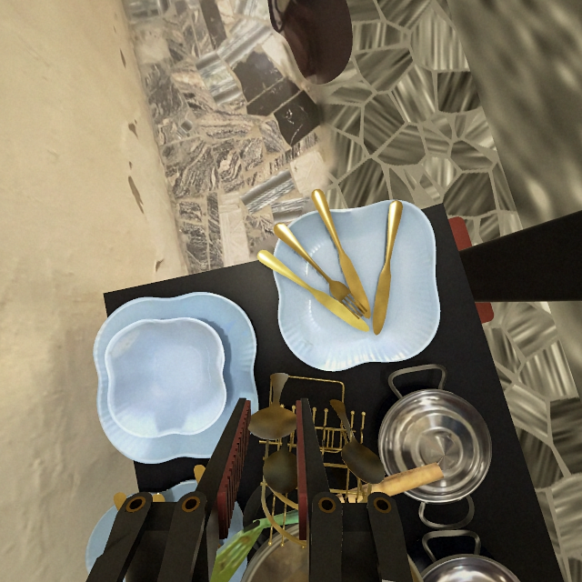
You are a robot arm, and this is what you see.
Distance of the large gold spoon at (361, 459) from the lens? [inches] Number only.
9.9
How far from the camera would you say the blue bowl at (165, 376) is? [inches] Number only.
17.0
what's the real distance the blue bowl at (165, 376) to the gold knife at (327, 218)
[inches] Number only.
14.2
